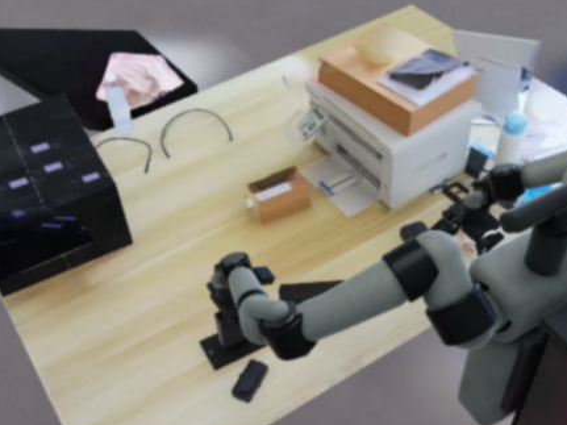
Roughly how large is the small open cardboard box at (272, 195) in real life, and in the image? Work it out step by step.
True size ~ 18.5 cm
Edge pixels: (247, 205), (308, 182)
Size in the image = sqrt((308 - 247)**2 + (205 - 182)**2) = 65 px
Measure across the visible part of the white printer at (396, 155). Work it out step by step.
True size ~ 46.9 cm
Edge pixels: (302, 142), (464, 165)
Size in the image = sqrt((464 - 302)**2 + (165 - 142)**2) = 164 px
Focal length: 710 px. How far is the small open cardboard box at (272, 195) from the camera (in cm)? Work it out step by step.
Distance = focal length * true size / size in the image = 710 * 18.5 / 65 = 202.1 cm
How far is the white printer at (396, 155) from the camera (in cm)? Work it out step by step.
Distance = focal length * true size / size in the image = 710 * 46.9 / 164 = 203.0 cm
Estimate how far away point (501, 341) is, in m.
1.175
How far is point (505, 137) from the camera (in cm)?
191.7
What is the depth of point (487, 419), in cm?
134.9
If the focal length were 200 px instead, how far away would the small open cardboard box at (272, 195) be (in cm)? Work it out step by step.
Distance = focal length * true size / size in the image = 200 * 18.5 / 65 = 56.9 cm
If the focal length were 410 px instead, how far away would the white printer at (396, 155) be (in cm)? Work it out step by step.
Distance = focal length * true size / size in the image = 410 * 46.9 / 164 = 117.2 cm
